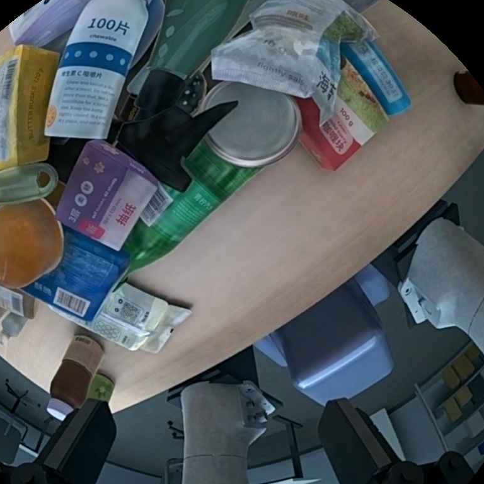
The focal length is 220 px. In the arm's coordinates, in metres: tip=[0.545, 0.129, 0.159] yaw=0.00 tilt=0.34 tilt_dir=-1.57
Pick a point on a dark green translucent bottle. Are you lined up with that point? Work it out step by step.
Dark green translucent bottle: at (183, 25)
Where the gripper would land: (215, 235)
Gap right in the image: about -0.021 m
Gap up in the image: about 0.187 m
Image right, in the arm's axes = (cos(yaw), sin(yaw)) = (cos(0.00), sin(0.00)) = (1.000, 0.000)
Image up, in the arm's axes = (-sin(yaw), cos(yaw)) = (0.000, 1.000)
Move = gap right * image right + gap up * image up = -0.021 * (1.000, 0.000) + 0.187 * (0.000, 1.000) = (-0.021, 0.187) m
Goal = tip + move = (0.545, 0.129) + (-0.021, 0.187) = (0.524, 0.316) m
Distance to move = sqrt((-0.021)^2 + 0.187^2) = 0.188 m
Lined up (within 0.02 m)? 0.188 >= 0.02, so no
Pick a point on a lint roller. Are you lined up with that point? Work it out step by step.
Lint roller: at (24, 180)
Where the gripper would land: (215, 235)
Gap right in the image: about -0.128 m
Gap up in the image: about 0.091 m
Image right, in the arm's axes = (cos(yaw), sin(yaw)) = (cos(0.00), sin(0.00)) = (1.000, 0.000)
Image up, in the arm's axes = (-sin(yaw), cos(yaw)) = (0.000, 1.000)
Move = gap right * image right + gap up * image up = -0.128 * (1.000, 0.000) + 0.091 * (0.000, 1.000) = (-0.128, 0.091) m
Goal = tip + move = (0.545, 0.129) + (-0.128, 0.091) = (0.417, 0.220) m
Distance to move = sqrt((-0.128)^2 + 0.091^2) = 0.157 m
Lined up (within 0.02 m)? 0.157 >= 0.02, so no
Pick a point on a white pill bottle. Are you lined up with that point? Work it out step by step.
White pill bottle: at (101, 51)
Where the gripper would land: (215, 235)
Gap right in the image: about -0.066 m
Gap up in the image: about 0.164 m
Image right, in the arm's axes = (cos(yaw), sin(yaw)) = (cos(0.00), sin(0.00)) = (1.000, 0.000)
Image up, in the arm's axes = (-sin(yaw), cos(yaw)) = (0.000, 1.000)
Move = gap right * image right + gap up * image up = -0.066 * (1.000, 0.000) + 0.164 * (0.000, 1.000) = (-0.066, 0.164) m
Goal = tip + move = (0.545, 0.129) + (-0.066, 0.164) = (0.479, 0.293) m
Distance to move = sqrt((-0.066)^2 + 0.164^2) = 0.177 m
Lined up (within 0.02 m)? 0.177 >= 0.02, so no
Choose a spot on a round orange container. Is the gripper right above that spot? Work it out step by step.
Round orange container: at (14, 258)
Where the gripper would land: (215, 235)
Gap right in the image: about -0.140 m
Gap up in the image: about 0.042 m (measured parallel to the ground, though from here the point appears below the landing spot)
Image right, in the arm's axes = (cos(yaw), sin(yaw)) = (cos(0.00), sin(0.00)) = (1.000, 0.000)
Image up, in the arm's axes = (-sin(yaw), cos(yaw)) = (0.000, 1.000)
Move = gap right * image right + gap up * image up = -0.140 * (1.000, 0.000) + 0.042 * (0.000, 1.000) = (-0.140, 0.042) m
Goal = tip + move = (0.545, 0.129) + (-0.140, 0.042) = (0.405, 0.171) m
Distance to move = sqrt((-0.140)^2 + 0.042^2) = 0.146 m
Lined up (within 0.02 m)? 0.146 >= 0.02, so no
